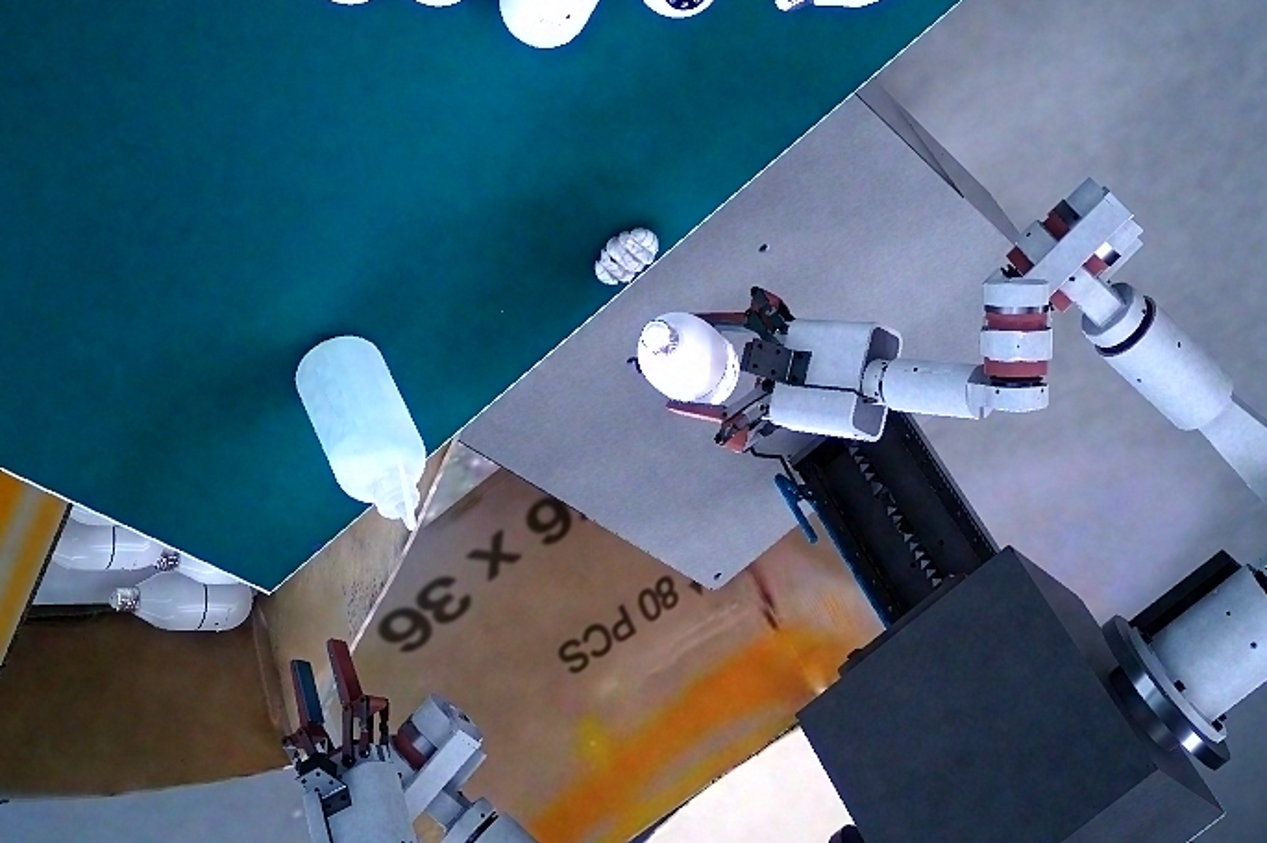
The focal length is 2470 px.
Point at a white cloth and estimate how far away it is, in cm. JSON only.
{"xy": [635, 246], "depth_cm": 203.3}
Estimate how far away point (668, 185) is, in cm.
202.4
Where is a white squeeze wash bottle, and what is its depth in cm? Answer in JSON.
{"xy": [372, 411], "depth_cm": 193.0}
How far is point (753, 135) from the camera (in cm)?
202.4
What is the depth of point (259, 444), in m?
2.041
